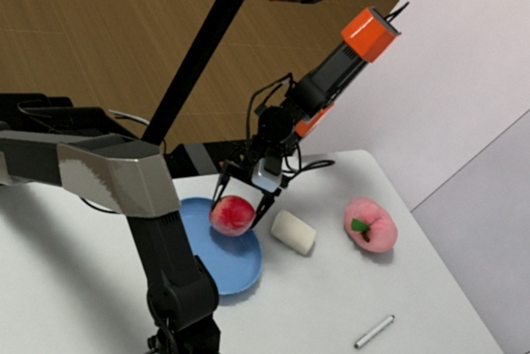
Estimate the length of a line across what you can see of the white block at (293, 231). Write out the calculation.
Real size ≈ 9.1 cm
Opposite edges: (274, 219), (312, 244)
Size in the image = sqrt((312 - 274)^2 + (244 - 219)^2) = 45 px
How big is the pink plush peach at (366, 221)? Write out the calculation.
Real size ≈ 12.8 cm
Opposite edges: (348, 203), (392, 247)
Size in the image = sqrt((392 - 348)^2 + (247 - 203)^2) = 62 px
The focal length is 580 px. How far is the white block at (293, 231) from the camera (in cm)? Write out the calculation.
Depth = focal length * real size / size in the image = 580 * 9.1 / 45 = 117.3 cm
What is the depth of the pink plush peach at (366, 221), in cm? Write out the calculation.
Depth = focal length * real size / size in the image = 580 * 12.8 / 62 = 119.7 cm
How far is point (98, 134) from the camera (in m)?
1.407
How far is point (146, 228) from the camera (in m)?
0.614
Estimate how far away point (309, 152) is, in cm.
163.9
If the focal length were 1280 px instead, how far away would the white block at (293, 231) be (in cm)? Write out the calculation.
Depth = focal length * real size / size in the image = 1280 * 9.1 / 45 = 258.8 cm
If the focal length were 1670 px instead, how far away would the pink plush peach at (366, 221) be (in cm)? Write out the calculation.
Depth = focal length * real size / size in the image = 1670 * 12.8 / 62 = 344.8 cm
